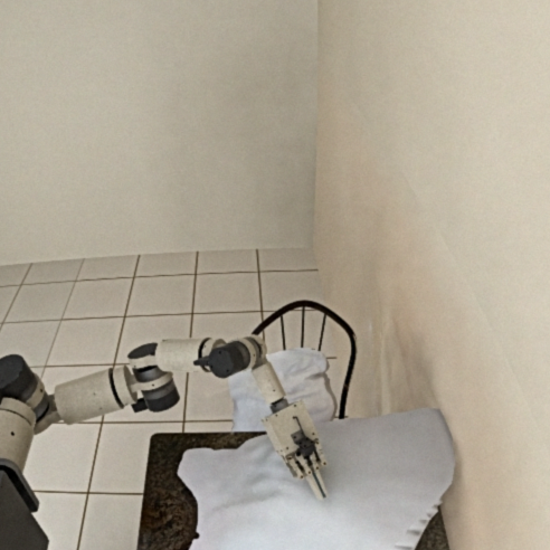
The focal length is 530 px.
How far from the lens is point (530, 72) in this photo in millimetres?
789

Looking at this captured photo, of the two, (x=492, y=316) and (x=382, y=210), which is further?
(x=382, y=210)

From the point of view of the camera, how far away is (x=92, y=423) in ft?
8.032

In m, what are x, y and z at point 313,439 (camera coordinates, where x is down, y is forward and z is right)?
(0.315, 0.993, 0.078)

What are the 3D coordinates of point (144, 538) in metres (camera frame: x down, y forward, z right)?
(0.616, 1.118, -0.300)

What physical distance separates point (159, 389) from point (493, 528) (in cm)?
75.8

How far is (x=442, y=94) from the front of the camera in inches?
47.19

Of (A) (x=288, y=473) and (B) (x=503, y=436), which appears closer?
(B) (x=503, y=436)

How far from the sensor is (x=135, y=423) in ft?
8.067

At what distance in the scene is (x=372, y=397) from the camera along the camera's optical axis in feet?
6.613

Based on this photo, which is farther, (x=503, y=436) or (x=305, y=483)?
(x=305, y=483)

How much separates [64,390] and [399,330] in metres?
1.036

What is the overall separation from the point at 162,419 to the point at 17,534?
1.711m

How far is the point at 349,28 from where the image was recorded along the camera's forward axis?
6.902 ft

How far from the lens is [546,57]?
73.4 cm

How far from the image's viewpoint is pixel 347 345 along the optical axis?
255.9 cm

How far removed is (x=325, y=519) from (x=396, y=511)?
5.87 inches
